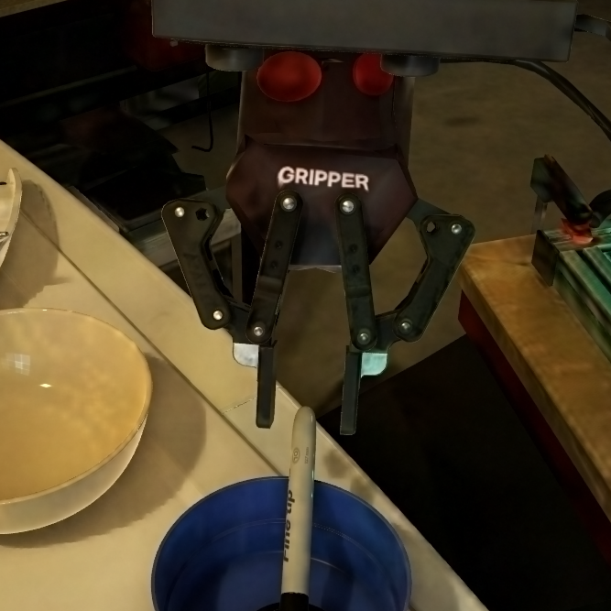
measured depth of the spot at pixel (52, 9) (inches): 54.4
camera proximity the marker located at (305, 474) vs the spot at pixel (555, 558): marker located at (305, 474)
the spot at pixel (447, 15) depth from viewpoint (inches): 13.3
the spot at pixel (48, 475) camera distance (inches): 20.0
